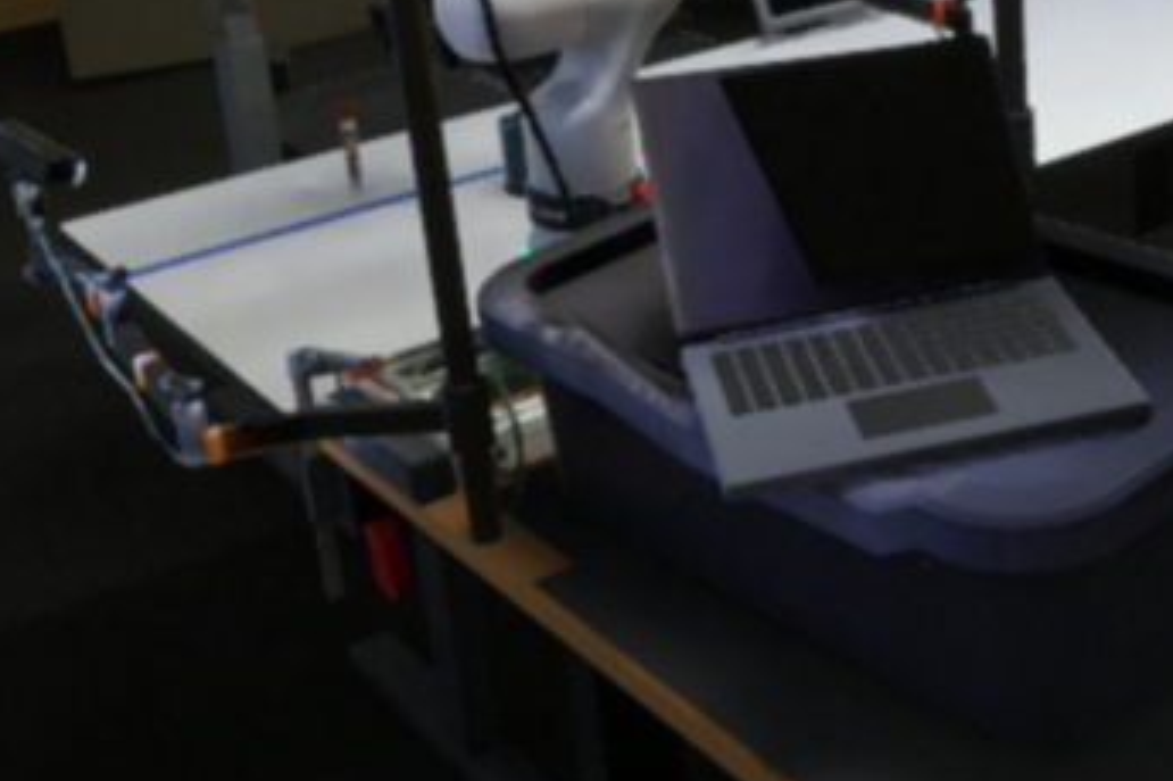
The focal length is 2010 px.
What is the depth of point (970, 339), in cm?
152.1
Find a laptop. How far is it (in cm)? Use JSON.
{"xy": [823, 182], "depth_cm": 161.4}
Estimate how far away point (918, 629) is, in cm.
142.8
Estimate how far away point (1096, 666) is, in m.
1.378
